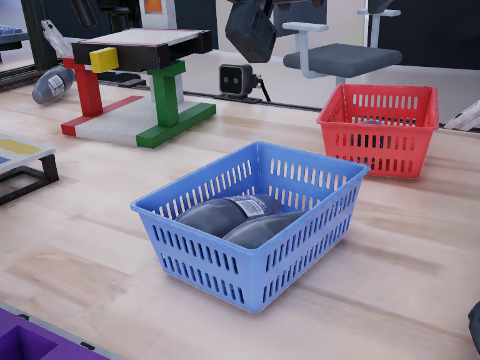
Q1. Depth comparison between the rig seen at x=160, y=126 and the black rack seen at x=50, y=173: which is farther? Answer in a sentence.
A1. As for the rig seen at x=160, y=126 and the black rack seen at x=50, y=173, the farther away is the rig.

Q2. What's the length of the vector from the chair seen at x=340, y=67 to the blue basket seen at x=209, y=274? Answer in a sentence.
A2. The blue basket seen at x=209, y=274 lies at a distance from the chair seen at x=340, y=67 of about 231.0 cm.

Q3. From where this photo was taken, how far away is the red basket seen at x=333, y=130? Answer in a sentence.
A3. The camera is separated from the red basket seen at x=333, y=130 by 50.3 cm.

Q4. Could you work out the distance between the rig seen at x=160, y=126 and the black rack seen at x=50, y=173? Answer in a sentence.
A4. The rig seen at x=160, y=126 and the black rack seen at x=50, y=173 sit about 15.8 cm from each other.

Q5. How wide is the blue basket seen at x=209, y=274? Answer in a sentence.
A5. The width of the blue basket seen at x=209, y=274 is about 17.1 cm.

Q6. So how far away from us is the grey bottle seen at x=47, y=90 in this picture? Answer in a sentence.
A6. In camera coordinates, the grey bottle seen at x=47, y=90 has a depth of 82.5 cm.

